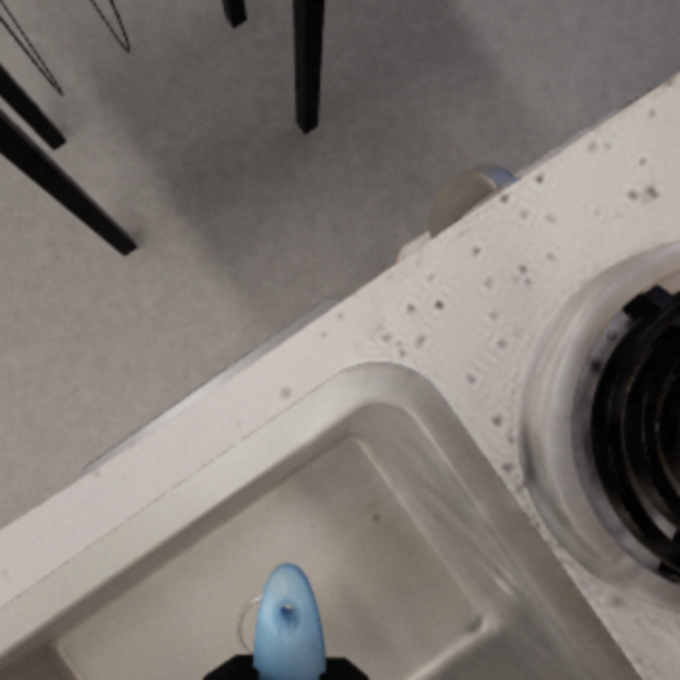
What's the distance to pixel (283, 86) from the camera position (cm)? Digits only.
85.1
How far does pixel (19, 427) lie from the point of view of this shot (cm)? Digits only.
62.4
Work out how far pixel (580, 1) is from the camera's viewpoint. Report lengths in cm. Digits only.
96.8
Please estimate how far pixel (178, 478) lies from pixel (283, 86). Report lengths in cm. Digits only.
92.5
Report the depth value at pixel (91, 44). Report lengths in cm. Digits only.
82.0
